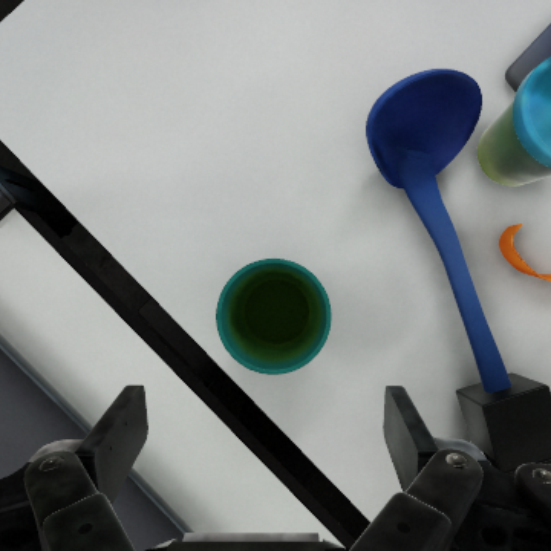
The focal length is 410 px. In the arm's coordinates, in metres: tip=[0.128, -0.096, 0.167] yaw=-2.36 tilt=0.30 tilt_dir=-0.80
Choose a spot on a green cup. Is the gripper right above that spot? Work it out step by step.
Green cup: at (286, 335)
Spot straight below the gripper: (276, 350)
Gap right in the picture ≈ 0.007 m
Gap up in the picture ≈ 0.009 m
Picture right, in the arm's axes = (cos(yaw), sin(yaw)) = (cos(-2.36), sin(-2.36)) = (-0.710, -0.704)
Picture up, in the arm's axes = (-sin(yaw), cos(yaw)) = (0.704, -0.710)
Move = gap right * picture right + gap up * picture up = 0.007 * (-0.710, -0.704) + 0.009 * (0.704, -0.710) = (0.001, -0.011) m
Target = tip + move = (0.128, -0.096) + (0.001, -0.011) = (0.129, -0.107) m
Length of the move = sqrt(0.001^2 + (-0.011)^2) = 0.011 m
Lined up (within 0.02 m)? 0.011 < 0.02, so yes
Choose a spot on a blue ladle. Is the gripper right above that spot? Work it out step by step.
Blue ladle: at (435, 123)
Spot straight below the gripper: (276, 350)
Gap right in the picture ≈ 0.114 m
Gap up in the picture ≈ 0.163 m
Picture right, in the arm's axes = (cos(yaw), sin(yaw)) = (cos(-2.36), sin(-2.36)) = (-0.710, -0.704)
Picture up, in the arm's axes = (-sin(yaw), cos(yaw)) = (0.704, -0.710)
Move = gap right * picture right + gap up * picture up = 0.114 * (-0.710, -0.704) + 0.163 * (0.704, -0.710) = (0.034, -0.196) m
Target = tip + move = (0.128, -0.096) + (0.034, -0.196) = (0.162, -0.292) m
Length of the move = sqrt(0.034^2 + (-0.196)^2) = 0.199 m
Lined up (within 0.02 m)? 0.199 >= 0.02, so no
